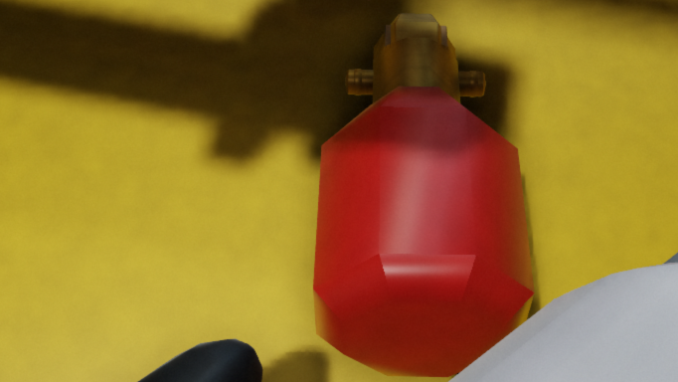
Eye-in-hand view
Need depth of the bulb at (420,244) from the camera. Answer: 109 mm
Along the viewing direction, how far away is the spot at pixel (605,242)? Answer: 143 mm
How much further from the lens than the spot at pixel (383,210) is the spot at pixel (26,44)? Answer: 47 mm
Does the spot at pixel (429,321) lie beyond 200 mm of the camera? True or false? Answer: false
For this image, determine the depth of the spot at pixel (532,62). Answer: 155 mm
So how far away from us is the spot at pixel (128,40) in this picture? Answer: 159 mm
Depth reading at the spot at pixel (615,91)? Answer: 153 mm
